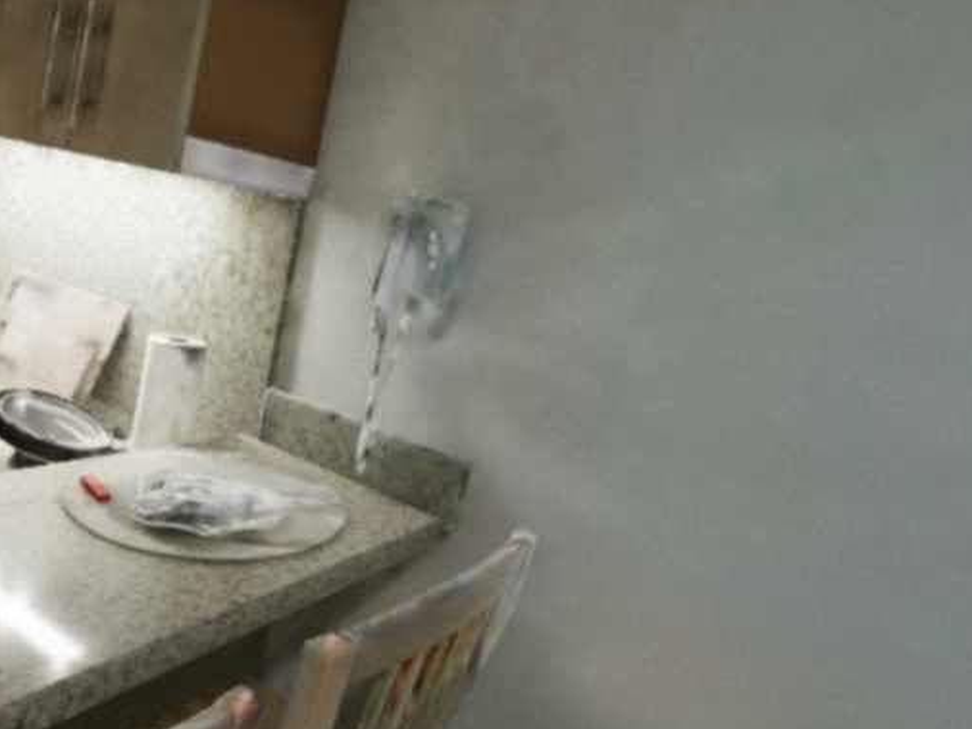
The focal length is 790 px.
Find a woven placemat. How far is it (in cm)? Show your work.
Pixel: (306, 516)
Edges: (59, 498), (346, 511)
Apparent size = sqrt((346 - 59)**2 + (511 - 498)**2) = 287 px
True size ~ 41.5 cm
Depth = focal length * true size / apparent size = 790 * 41.5 / 287 = 114.2 cm
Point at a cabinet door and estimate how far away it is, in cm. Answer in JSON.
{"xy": [137, 52], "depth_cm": 129.9}
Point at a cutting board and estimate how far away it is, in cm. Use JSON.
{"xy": [62, 345], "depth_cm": 179.7}
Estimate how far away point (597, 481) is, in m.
1.203
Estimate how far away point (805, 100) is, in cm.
107.3
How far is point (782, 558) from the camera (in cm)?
106.5
